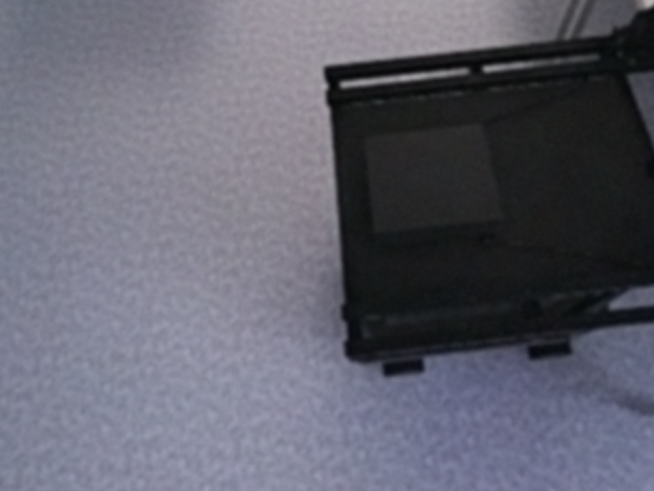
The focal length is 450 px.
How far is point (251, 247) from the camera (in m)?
1.740
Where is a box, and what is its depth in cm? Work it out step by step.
Location: (429, 161)
Edges: (369, 191), (494, 177)
Span in the image = √((494 - 369)² + (191 - 177)²) = 126 px
True span ≈ 25.9 cm
Distance from the camera = focal length × true span / span in the image = 450 × 25.9 / 126 = 92.5 cm
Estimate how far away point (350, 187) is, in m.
1.011
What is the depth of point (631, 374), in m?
1.524
